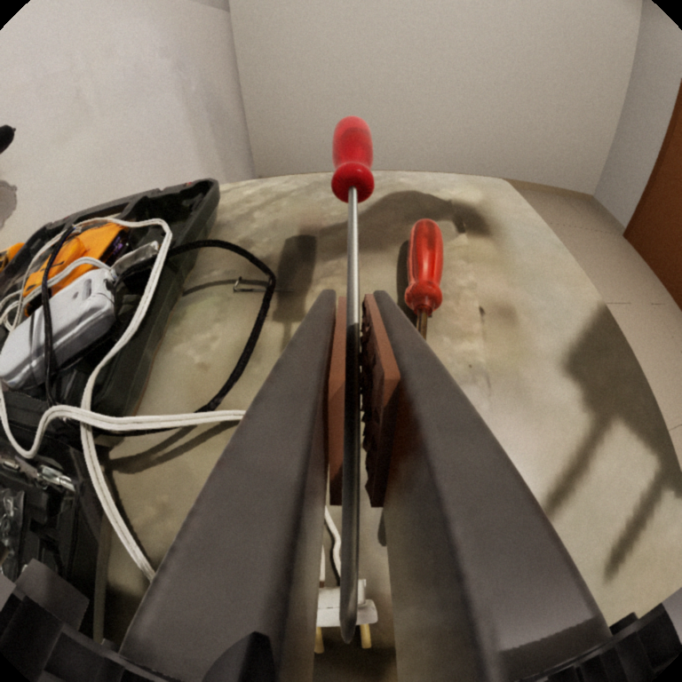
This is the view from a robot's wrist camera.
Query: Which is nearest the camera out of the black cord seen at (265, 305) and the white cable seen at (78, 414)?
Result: The white cable is closest.
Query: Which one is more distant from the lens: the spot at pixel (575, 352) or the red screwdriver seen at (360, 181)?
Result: the spot at pixel (575, 352)
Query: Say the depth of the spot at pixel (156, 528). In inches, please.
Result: Roughly 5.0in from the viewpoint.
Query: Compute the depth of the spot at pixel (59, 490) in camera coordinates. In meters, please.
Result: Its depth is about 0.125m.
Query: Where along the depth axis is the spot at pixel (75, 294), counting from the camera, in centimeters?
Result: About 17.0cm from the camera.
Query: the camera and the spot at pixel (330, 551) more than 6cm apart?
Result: yep
